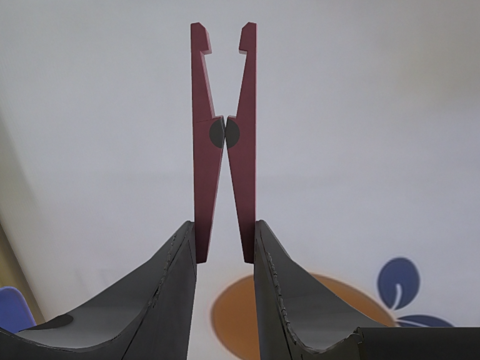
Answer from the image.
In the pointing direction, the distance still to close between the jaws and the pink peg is 1.6 centimeters.
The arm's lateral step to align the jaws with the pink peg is 0.5 centimeters to the left.
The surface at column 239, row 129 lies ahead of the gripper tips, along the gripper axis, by 1.6 centimeters.
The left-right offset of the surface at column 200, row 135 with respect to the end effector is 0.7 centimeters to the left.
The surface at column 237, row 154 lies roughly 2.0 centimeters from the fingertips.
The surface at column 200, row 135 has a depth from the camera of 13.8 centimeters.
